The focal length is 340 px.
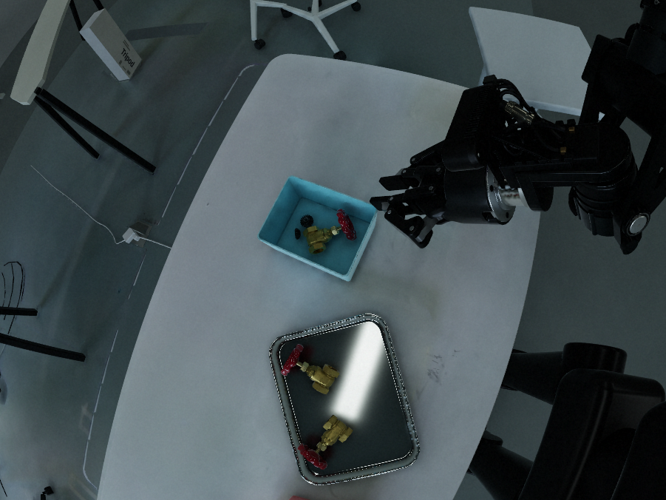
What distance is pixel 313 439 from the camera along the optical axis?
1.431 ft

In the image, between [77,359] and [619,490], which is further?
[77,359]

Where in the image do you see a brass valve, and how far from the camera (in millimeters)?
(313, 240), 491 millimeters

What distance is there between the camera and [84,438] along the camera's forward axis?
1.213 meters

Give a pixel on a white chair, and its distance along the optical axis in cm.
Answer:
(287, 9), 164.7 cm

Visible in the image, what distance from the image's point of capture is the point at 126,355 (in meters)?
1.301

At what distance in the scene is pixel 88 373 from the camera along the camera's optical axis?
1305 mm

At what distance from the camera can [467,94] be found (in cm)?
24.8

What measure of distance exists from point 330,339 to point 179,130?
5.198 ft

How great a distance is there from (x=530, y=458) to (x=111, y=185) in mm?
2390

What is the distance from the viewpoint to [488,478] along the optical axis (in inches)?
20.82

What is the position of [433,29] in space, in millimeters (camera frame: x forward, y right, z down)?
(1560, 574, -1241)

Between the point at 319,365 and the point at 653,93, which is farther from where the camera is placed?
the point at 319,365

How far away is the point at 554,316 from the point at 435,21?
167.6 centimetres

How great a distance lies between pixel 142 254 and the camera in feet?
4.674

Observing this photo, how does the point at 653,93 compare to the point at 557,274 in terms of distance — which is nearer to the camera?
the point at 653,93

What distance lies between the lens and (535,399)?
3.374 feet

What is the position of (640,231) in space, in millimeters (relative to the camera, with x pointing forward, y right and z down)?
(177, 229, -13)

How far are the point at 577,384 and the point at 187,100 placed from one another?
2024 millimetres
